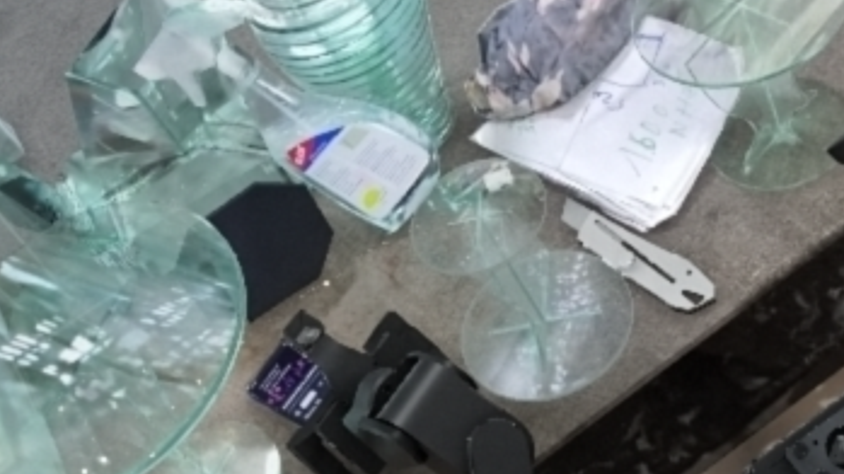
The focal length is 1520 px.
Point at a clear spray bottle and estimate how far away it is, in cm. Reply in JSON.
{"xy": [301, 134], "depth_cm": 135.7}
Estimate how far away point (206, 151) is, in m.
1.51
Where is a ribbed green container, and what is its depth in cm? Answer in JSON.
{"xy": [376, 51], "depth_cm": 133.7}
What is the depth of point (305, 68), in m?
1.35
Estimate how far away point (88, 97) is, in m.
1.43
